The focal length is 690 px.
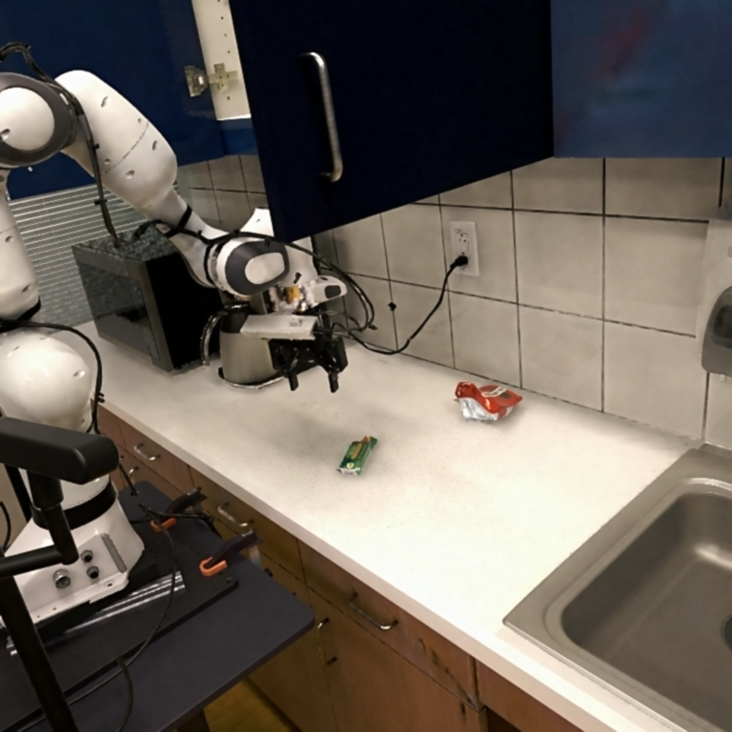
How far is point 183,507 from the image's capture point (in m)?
1.254

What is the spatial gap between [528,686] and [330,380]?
605mm

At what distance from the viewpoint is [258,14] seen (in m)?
0.566

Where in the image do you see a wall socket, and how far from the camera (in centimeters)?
(472, 271), 152.7 centimeters

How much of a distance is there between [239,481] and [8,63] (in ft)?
2.860

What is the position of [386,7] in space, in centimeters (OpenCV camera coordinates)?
(1.9, -33.8, 65.1)

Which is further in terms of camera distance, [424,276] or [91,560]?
[424,276]

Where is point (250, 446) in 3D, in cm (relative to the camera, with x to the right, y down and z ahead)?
(-24.8, 17.2, 147.8)

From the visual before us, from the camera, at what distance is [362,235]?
1.778m

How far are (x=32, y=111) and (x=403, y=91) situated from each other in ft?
1.416

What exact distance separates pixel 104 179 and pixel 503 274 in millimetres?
840

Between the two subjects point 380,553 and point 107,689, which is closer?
point 107,689

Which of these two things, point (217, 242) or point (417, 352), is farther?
point (417, 352)

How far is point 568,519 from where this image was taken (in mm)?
1110

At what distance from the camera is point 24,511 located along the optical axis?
1181 millimetres

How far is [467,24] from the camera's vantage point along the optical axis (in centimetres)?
72.6

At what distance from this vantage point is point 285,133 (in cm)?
60.7

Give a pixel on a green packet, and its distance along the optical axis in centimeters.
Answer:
(352, 459), 132.4 centimeters

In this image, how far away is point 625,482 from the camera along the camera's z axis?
118.0cm
